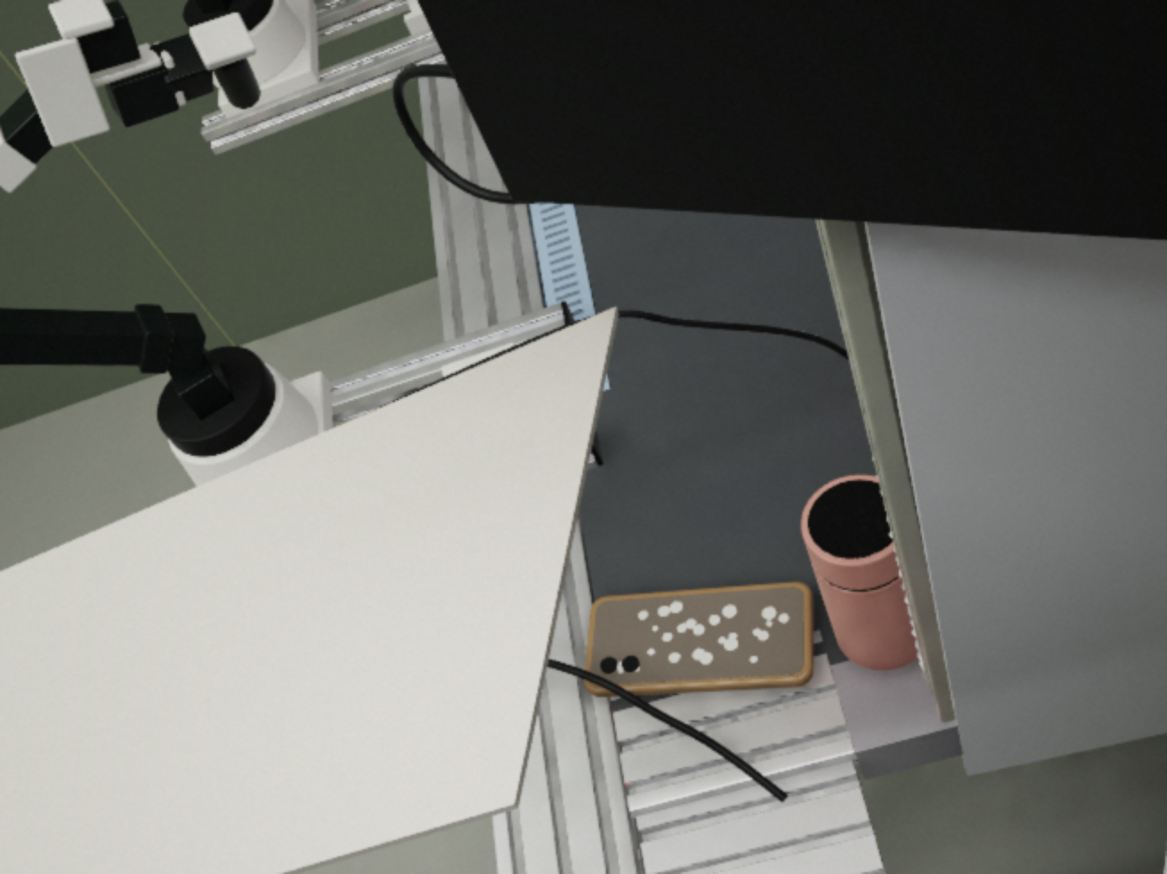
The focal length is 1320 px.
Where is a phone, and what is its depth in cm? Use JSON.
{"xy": [730, 653], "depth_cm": 85.6}
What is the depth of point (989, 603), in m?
0.667
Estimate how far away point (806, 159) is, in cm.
39.6
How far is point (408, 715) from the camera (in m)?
0.481
